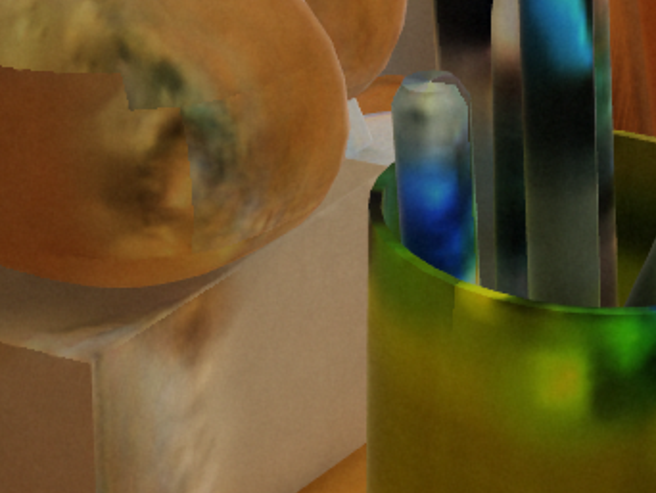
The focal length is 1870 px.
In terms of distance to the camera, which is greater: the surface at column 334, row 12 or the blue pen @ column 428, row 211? surface at column 334, row 12
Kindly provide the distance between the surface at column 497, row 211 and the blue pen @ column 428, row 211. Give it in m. 0.026
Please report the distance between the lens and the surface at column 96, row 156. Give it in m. 0.333
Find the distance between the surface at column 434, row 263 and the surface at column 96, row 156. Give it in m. 0.083
